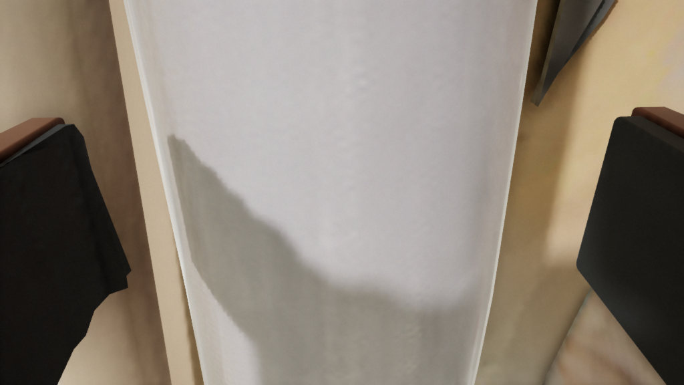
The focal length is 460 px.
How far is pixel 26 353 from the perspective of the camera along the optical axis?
0.166 feet

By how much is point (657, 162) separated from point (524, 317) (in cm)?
14.5

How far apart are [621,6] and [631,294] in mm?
106

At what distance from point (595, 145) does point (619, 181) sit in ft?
0.331

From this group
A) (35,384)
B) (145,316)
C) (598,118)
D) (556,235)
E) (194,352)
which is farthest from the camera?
(194,352)

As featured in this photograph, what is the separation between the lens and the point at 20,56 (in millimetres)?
85

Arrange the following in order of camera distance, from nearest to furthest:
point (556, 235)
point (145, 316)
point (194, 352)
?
point (145, 316) < point (556, 235) < point (194, 352)

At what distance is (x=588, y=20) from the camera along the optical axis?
0.415 ft

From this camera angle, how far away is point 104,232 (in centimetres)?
6.7

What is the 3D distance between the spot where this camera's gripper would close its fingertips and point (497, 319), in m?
0.141

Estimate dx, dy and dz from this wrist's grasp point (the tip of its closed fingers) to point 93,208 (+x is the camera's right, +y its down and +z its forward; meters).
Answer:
(-0.036, 0.001, -0.003)

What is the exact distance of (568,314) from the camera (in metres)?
0.184

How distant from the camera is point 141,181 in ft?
0.508

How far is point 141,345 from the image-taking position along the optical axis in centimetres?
12.7

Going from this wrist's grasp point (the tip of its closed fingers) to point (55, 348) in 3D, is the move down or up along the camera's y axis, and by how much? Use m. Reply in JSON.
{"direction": "down", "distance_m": 0.018}

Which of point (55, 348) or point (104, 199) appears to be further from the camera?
point (104, 199)

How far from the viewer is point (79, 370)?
0.394ft

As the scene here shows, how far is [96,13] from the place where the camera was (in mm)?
92

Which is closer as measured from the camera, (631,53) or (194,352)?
(631,53)

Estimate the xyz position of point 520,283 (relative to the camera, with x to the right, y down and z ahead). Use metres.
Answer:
(0.068, 0.035, 0.177)

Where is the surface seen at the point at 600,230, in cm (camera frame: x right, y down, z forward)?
(3.7, 0.5, 6.7)

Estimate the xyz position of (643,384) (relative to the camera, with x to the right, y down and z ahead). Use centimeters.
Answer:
(9.5, 6.1, 14.6)

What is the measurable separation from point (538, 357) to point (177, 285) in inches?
5.93

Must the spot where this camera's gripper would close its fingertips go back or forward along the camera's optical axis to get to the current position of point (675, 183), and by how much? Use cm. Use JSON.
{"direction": "back", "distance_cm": 1.7}

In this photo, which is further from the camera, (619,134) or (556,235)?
(556,235)

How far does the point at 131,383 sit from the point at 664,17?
183 mm
